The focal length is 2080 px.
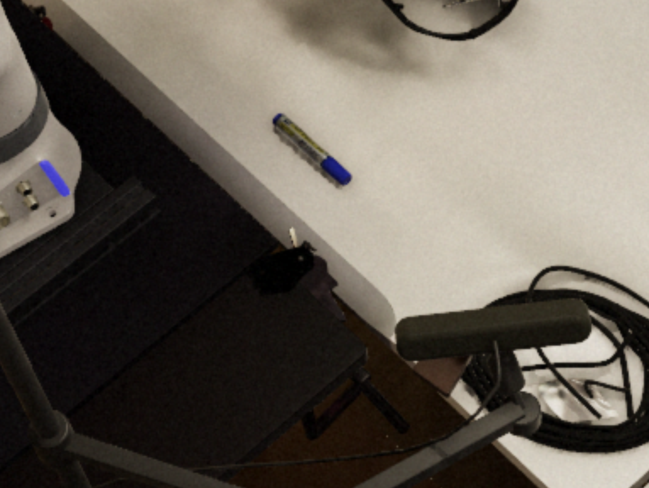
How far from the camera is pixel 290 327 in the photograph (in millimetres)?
2288

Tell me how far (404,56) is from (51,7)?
46.1cm

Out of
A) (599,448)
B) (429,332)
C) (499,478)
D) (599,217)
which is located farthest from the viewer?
(499,478)

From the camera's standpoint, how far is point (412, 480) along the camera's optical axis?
6.156ft

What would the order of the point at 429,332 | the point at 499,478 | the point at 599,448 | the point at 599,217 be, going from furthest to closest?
the point at 499,478, the point at 599,217, the point at 599,448, the point at 429,332

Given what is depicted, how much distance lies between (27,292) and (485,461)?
3.247ft

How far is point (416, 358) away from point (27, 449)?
0.572 metres

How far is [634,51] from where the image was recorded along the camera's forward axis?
8.246 feet

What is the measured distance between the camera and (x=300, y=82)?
254.3 cm

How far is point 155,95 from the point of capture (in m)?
2.559

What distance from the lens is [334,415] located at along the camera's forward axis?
234.6 centimetres

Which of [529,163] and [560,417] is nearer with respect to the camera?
[560,417]

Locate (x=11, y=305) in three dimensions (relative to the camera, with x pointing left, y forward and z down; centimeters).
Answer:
(34.1, 227.3, 6.7)

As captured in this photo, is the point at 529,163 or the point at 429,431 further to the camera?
the point at 429,431

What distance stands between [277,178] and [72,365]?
0.361 m

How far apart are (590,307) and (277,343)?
35.5 centimetres

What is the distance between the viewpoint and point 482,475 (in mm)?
3040

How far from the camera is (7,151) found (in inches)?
87.60

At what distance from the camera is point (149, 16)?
2.620m

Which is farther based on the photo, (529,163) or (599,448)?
(529,163)

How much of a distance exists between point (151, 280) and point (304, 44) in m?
0.415

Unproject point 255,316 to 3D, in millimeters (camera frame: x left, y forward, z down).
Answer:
(77, 2300, 80)

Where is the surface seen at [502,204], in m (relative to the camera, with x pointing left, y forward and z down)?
(-0.208, 2.424, -0.046)
